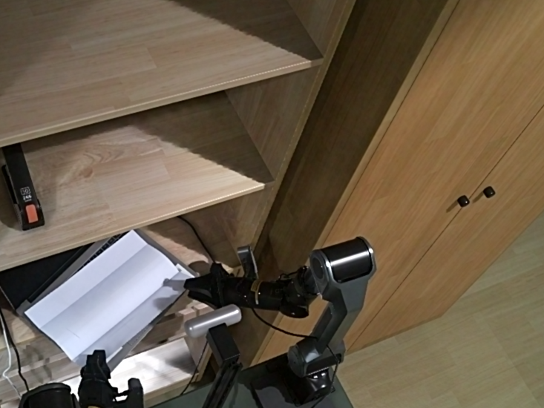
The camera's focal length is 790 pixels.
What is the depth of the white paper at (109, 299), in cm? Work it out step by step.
Physical size ≈ 29.4 cm
Endpoints: (56, 342), (165, 255)
Size in pixels = sqrt((165 - 56)^2 + (342 - 255)^2) = 139 px
Depth = focal length * physical size / size in pixels = 790 * 29.4 / 139 = 167.1 cm
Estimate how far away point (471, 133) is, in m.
1.416
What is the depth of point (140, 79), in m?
1.114
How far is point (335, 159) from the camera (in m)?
1.385
